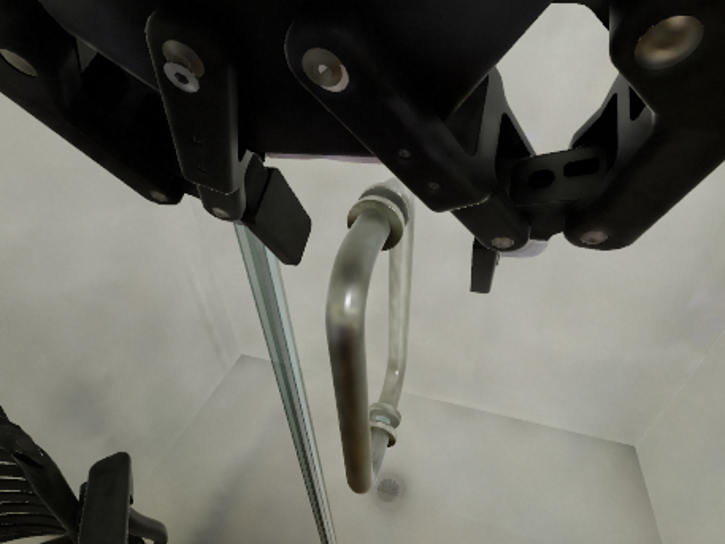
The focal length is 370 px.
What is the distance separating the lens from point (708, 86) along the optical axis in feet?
0.144

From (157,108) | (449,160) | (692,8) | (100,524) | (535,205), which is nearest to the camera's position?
(692,8)

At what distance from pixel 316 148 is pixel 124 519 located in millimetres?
600

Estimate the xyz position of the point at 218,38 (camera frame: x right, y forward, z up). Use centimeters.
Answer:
(-2.1, 5.5, 3.4)

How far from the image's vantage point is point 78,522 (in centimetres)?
48.8

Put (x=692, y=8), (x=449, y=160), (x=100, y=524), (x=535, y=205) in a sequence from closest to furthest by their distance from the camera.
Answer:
1. (x=692, y=8)
2. (x=449, y=160)
3. (x=535, y=205)
4. (x=100, y=524)

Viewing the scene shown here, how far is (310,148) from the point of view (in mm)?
78

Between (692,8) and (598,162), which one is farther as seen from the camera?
(598,162)

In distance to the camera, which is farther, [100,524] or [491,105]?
[100,524]

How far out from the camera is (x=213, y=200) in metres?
0.106

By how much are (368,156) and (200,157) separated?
36 millimetres

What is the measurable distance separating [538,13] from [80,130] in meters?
0.099

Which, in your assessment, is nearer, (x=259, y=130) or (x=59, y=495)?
(x=259, y=130)

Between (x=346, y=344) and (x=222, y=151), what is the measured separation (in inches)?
4.34

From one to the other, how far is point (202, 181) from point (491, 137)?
6.6 cm

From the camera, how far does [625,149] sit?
6.0 cm

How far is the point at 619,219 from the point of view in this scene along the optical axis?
7.0cm

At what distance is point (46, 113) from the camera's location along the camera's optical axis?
0.282ft

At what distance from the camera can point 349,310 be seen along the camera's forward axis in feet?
0.525

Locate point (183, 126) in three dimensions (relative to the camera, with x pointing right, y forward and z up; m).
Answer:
(-0.034, 0.071, 0.028)

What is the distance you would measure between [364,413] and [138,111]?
6.66 inches

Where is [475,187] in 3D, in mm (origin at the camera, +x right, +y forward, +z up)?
(21, 67, 15)

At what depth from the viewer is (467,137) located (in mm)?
72
